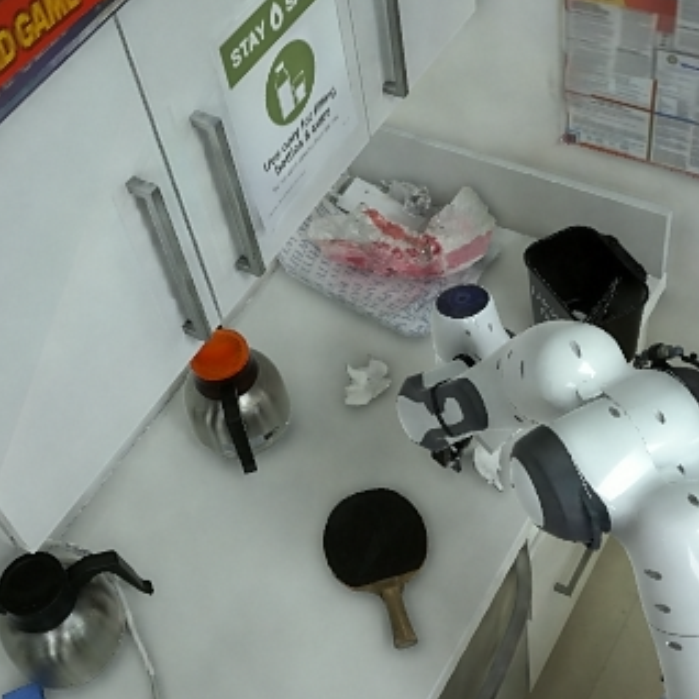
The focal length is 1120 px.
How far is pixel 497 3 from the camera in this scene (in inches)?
64.31

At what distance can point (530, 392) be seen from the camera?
109.4 centimetres

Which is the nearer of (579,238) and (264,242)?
(264,242)

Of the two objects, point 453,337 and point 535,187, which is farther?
point 535,187

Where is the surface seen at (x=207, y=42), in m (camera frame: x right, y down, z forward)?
(-0.142, -0.306, 1.105)

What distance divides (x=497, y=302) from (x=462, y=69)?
392 millimetres

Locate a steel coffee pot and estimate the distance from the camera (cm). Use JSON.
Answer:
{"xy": [234, 401], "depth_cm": 162.7}

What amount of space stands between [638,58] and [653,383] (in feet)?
2.337

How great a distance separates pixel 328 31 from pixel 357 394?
66.8 centimetres

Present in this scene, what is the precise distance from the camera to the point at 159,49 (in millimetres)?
1046

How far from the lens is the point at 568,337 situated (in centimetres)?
106.8

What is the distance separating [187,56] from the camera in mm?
1086

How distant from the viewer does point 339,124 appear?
4.556 ft

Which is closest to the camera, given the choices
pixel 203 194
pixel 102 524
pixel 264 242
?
pixel 203 194

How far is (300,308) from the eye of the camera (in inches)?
76.45

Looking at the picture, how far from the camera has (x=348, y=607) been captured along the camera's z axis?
1594 millimetres

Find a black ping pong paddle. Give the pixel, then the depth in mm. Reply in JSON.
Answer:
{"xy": [392, 550], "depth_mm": 1624}

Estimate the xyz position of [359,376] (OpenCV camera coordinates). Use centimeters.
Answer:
(1.6, 4.3, 178.5)

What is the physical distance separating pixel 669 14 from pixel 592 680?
1.433 m
